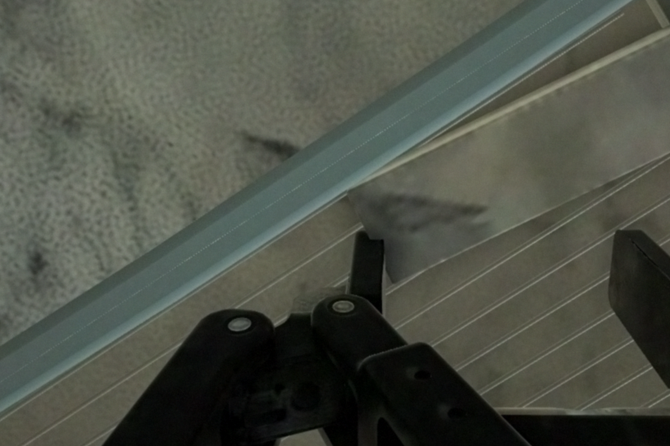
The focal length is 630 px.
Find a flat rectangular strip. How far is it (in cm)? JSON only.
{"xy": [657, 70], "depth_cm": 14.8}
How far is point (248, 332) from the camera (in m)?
0.109
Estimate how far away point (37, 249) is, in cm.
17.5
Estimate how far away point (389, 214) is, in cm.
15.1
